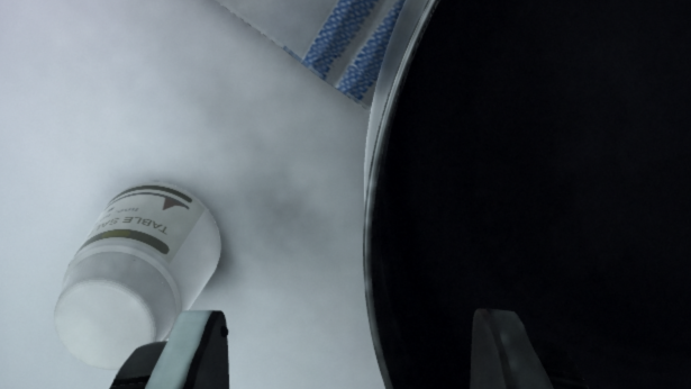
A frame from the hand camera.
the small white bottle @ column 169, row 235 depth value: 266 mm.
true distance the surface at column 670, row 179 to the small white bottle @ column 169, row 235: 168 mm.
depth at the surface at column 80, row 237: 306 mm.
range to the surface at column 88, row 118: 291 mm.
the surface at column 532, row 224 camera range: 289 mm.
